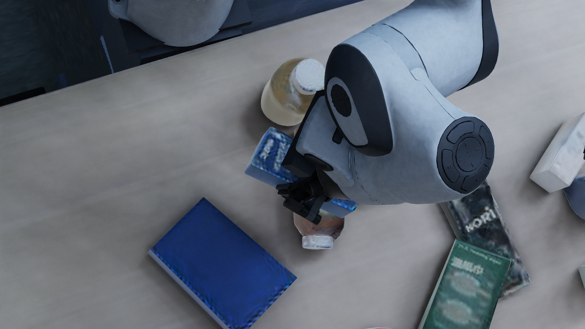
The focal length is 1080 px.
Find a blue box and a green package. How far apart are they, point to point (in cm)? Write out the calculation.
Blue box: at (220, 289), depth ≈ 132.7 cm
Green package: at (462, 289), depth ≈ 138.4 cm
Difference in the image plane ≈ 30.7 cm
Depth difference = 138.4 - 132.7 = 5.7 cm
Straight-line distance = √(difference in the image plane² + depth difference²) = √(30.7² + 5.7²) = 31.2 cm
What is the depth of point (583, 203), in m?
1.455
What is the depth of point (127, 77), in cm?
139.8
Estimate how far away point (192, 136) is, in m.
1.402
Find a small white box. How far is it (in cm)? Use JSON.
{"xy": [555, 166], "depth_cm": 143.4}
